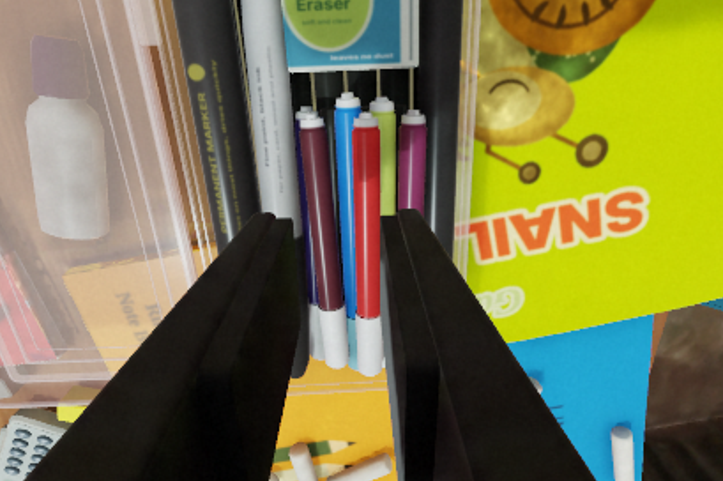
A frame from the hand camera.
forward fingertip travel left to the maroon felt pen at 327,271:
4.7 cm
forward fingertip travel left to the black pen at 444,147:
5.0 cm
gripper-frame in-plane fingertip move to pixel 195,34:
left: 3.7 cm / up: 4.3 cm
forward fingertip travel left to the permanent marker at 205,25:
4.7 cm
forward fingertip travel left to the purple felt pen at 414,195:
4.7 cm
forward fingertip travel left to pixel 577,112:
7.3 cm
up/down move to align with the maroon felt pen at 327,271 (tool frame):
down: 2.4 cm
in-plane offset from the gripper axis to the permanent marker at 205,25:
left: 3.4 cm / up: 4.5 cm
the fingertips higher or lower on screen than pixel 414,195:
lower
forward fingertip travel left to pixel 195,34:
4.6 cm
